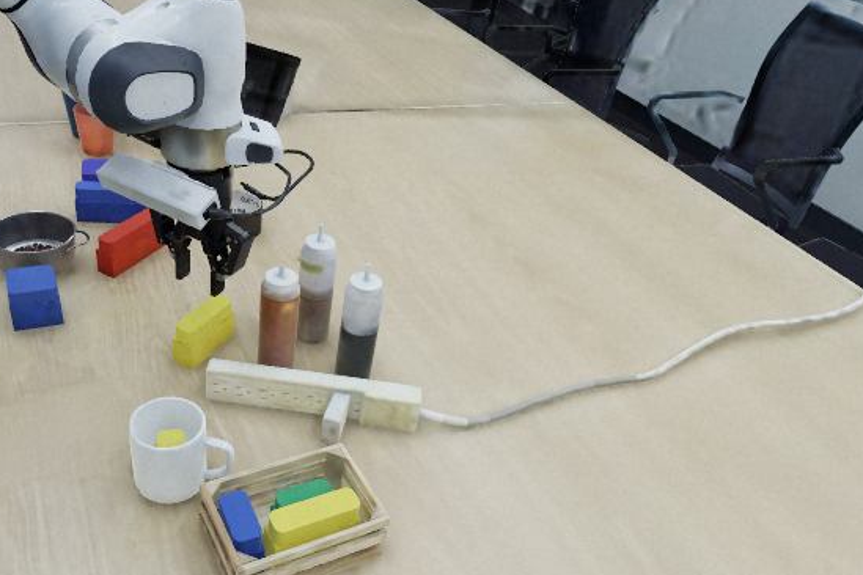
* **point-to-point distance the white power strip at pixel column 264, row 388–the blue toy brick at pixel column 24, row 296:** 34.3 cm.
* **the yellow toy brick at pixel column 194, row 333 longest dimension:** 10.0 cm.
* **the yellow toy brick at pixel column 194, row 333 depth (from camera):** 93.7 cm.
* **the yellow toy brick at pixel column 194, row 333 ↔ the metal pot at pixel column 14, row 234 distance:** 39.4 cm.
